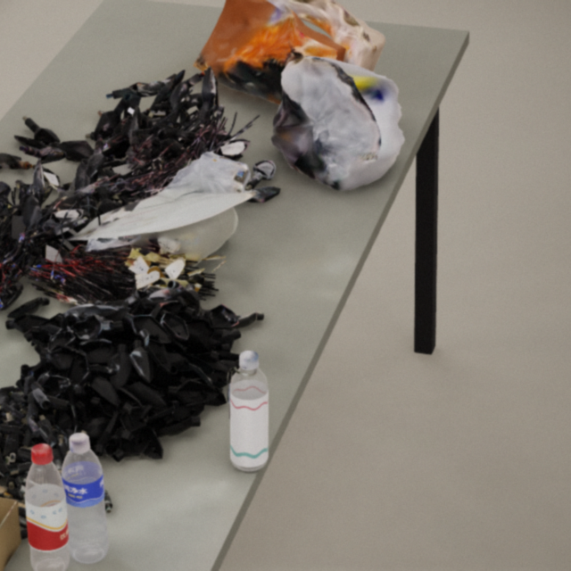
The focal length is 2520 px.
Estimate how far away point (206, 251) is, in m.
4.86
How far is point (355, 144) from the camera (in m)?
5.11
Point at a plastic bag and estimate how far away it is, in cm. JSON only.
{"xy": [357, 146], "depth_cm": 510.1}
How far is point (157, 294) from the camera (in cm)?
451.9
